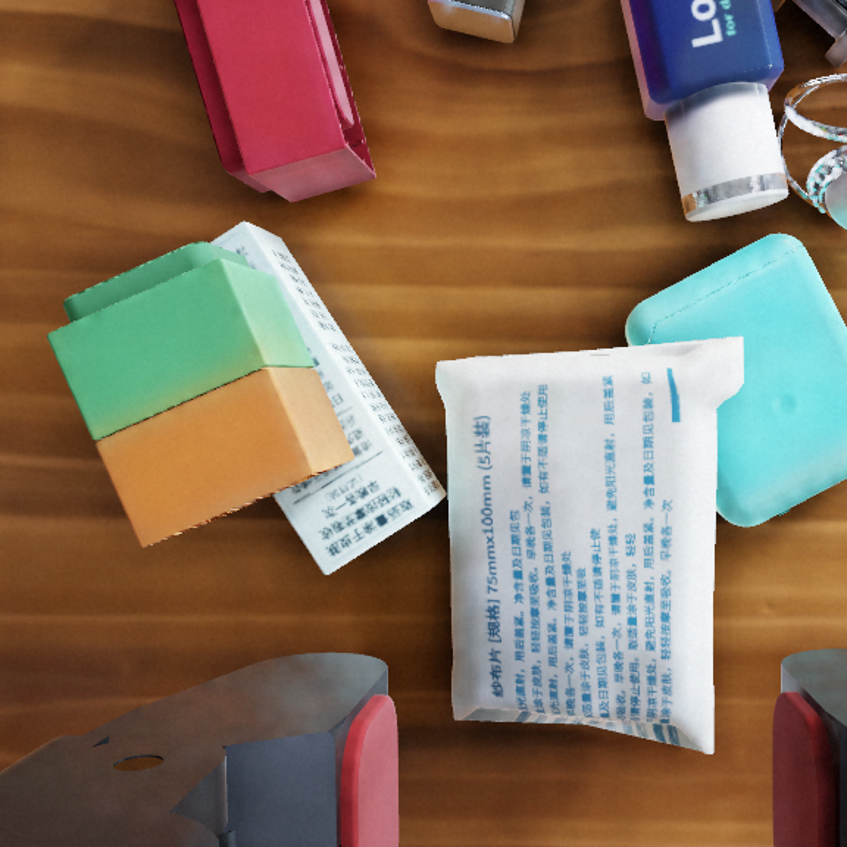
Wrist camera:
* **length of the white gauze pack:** 0.075 m
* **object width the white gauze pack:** 0.052 m
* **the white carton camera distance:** 0.210 m
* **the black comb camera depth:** 0.219 m
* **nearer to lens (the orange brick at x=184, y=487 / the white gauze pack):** the orange brick
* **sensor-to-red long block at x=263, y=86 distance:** 0.201 m
